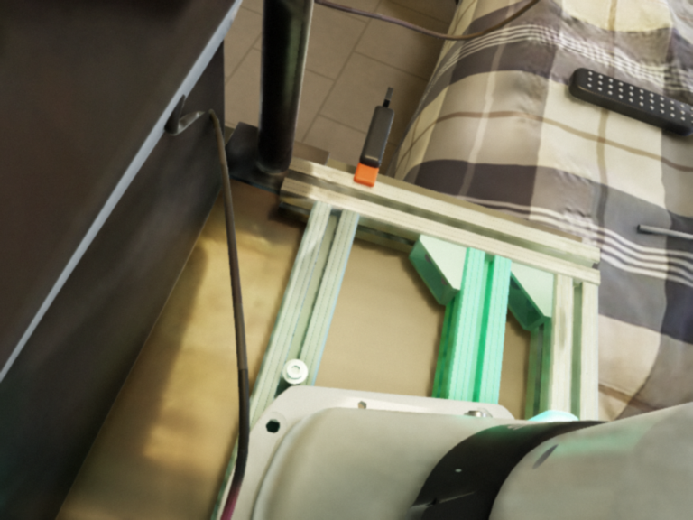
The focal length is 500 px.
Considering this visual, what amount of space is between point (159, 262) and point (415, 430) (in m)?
0.199

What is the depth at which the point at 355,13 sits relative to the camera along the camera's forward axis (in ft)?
1.329

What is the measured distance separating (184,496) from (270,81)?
28.4 cm

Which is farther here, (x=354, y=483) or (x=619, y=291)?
(x=619, y=291)

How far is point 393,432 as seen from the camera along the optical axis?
24.0 centimetres

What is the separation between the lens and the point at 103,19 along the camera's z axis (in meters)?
0.221

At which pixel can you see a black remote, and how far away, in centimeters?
(660, 106), 63.9 centimeters

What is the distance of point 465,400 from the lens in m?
0.345

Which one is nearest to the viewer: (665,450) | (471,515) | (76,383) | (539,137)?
(665,450)

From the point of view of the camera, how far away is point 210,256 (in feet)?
1.321

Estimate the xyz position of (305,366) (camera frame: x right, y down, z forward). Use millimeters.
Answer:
(-27, 69, 325)

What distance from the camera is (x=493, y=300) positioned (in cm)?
38.4

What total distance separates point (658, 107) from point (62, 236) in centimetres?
70.1

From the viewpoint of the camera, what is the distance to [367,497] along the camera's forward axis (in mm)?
220

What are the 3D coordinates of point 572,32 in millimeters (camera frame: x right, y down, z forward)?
(323, -326, 716)

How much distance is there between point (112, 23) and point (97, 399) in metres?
0.213

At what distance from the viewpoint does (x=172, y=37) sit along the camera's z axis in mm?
223
